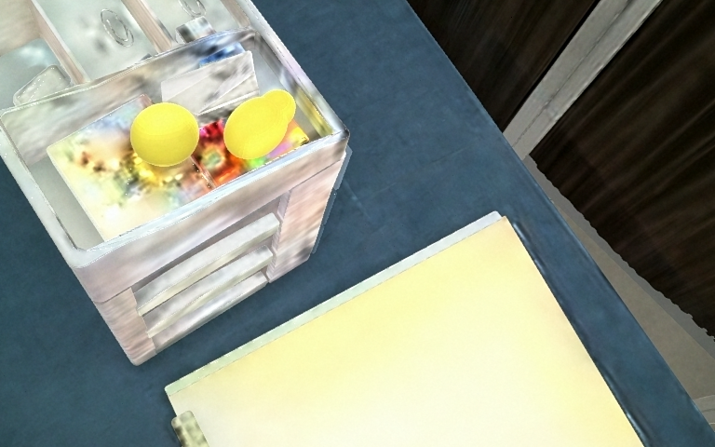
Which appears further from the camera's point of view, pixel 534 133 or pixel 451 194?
pixel 534 133

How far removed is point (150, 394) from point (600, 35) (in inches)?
24.19

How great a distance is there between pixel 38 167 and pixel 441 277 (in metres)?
0.311

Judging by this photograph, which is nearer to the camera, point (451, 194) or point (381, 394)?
point (381, 394)

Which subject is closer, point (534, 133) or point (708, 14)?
point (708, 14)

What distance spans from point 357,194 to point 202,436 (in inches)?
8.44

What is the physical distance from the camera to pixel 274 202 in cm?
49.7

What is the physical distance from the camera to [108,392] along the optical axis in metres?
0.574

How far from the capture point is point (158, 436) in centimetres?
56.9

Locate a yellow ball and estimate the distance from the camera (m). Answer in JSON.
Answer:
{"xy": [157, 129], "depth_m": 0.392}

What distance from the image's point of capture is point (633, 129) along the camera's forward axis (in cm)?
95.8

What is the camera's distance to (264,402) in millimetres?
580

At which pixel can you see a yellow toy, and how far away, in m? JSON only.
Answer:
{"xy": [269, 125], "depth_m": 0.403}

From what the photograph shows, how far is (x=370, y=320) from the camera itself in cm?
60.8

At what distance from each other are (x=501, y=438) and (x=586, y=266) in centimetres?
15.3

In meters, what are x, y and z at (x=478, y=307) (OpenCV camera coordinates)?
(0.092, 0.064, 0.621)

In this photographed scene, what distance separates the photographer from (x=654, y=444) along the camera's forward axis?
609 millimetres

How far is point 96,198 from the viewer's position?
0.406m

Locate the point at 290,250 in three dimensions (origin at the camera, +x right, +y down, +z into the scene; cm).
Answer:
(-4.5, 1.8, 56.0)
